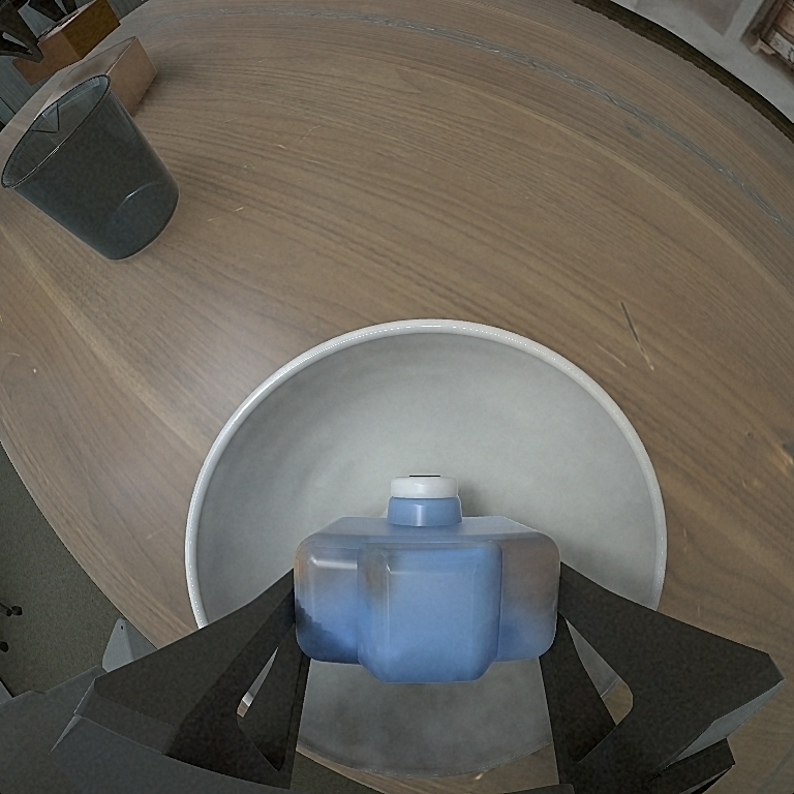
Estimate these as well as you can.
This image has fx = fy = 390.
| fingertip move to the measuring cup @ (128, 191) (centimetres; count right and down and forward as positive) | (-14.9, -13.8, 8.6) |
